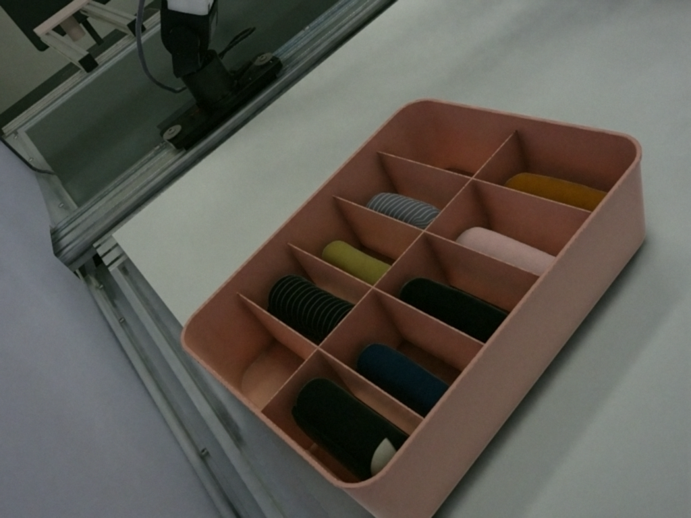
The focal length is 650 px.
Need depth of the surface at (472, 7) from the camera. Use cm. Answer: Approx. 83.5cm
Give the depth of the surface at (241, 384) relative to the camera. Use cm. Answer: Approx. 55.7cm
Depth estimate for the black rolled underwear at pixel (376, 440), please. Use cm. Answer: Approx. 38.9cm
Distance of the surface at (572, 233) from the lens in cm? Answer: Approx. 46.6cm
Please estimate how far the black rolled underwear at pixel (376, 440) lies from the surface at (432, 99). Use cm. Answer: Approx. 32.1cm
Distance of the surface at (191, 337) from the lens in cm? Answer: Approx. 51.7cm
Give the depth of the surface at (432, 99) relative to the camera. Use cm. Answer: Approx. 58.0cm
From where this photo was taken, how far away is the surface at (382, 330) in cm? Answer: Approx. 49.5cm
